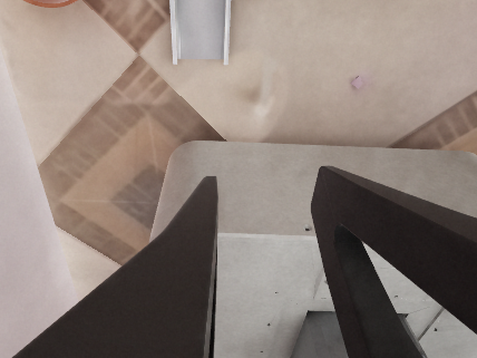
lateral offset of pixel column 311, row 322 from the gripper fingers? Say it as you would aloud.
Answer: right by one hundred five millimetres
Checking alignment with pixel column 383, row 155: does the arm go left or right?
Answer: right
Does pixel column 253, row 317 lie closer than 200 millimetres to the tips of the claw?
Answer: nope
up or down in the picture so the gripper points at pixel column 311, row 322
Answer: down
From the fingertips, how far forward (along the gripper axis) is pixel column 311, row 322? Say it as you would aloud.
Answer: one hundred thirty-one millimetres
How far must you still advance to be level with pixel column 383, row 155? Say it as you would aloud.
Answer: three hundred two millimetres
